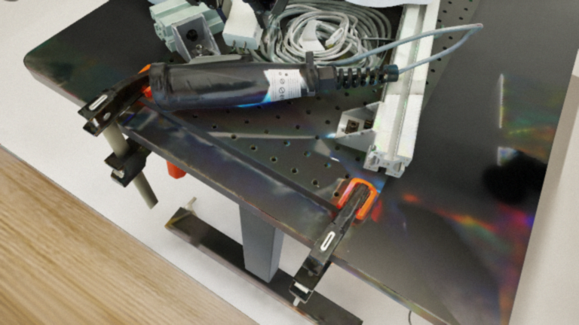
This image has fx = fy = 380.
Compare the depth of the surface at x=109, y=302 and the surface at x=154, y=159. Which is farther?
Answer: The surface at x=154, y=159.
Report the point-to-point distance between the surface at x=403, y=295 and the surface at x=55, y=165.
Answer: 1207 mm.
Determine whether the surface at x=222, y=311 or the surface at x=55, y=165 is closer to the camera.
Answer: The surface at x=222, y=311.
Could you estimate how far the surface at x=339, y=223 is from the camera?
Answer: 330 mm.
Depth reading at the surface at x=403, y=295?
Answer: 347 mm.
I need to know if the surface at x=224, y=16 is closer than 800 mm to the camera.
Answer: Yep.
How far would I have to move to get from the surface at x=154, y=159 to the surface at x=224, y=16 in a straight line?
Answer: 922 mm.
